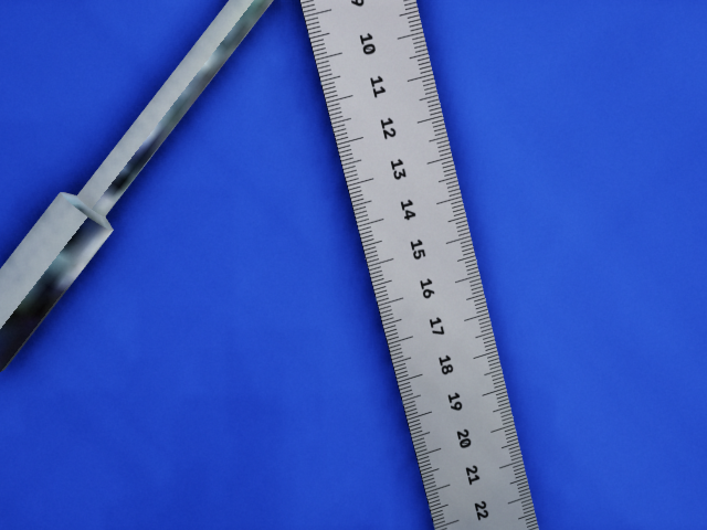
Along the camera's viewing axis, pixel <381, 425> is 0.252 m out.
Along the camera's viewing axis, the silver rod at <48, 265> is 0.226 m out.
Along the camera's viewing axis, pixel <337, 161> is 0.243 m out.
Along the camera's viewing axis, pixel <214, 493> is 0.250 m out.
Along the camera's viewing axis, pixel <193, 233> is 0.241 m out.
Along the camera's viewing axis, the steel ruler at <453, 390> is 0.248 m out.
